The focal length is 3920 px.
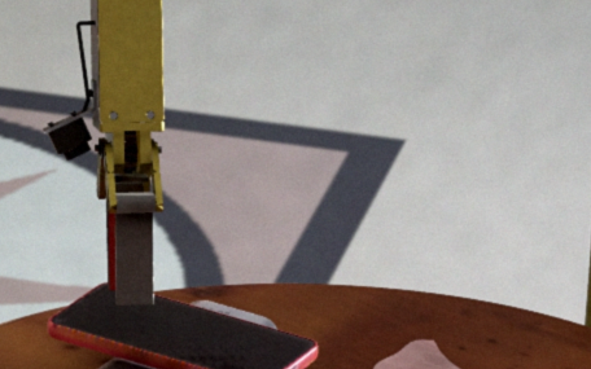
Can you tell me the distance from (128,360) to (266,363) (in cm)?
9.1

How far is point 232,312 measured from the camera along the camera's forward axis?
8.556 feet

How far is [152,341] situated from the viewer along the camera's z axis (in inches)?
99.97

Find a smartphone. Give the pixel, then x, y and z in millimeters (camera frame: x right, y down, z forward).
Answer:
[209,337], at (-56, 99, 2548)

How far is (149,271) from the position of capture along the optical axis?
244.7 centimetres

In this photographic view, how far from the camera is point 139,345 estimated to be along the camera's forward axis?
8.312 feet

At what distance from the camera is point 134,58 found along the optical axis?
2.441m

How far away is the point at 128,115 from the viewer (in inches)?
96.19

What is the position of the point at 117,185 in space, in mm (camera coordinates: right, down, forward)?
(-115, 1, 2535)

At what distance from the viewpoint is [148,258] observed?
2.445 metres

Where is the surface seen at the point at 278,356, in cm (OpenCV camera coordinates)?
(-1.1, 11.1, 252.6)

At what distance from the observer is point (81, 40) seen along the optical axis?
8.109 feet
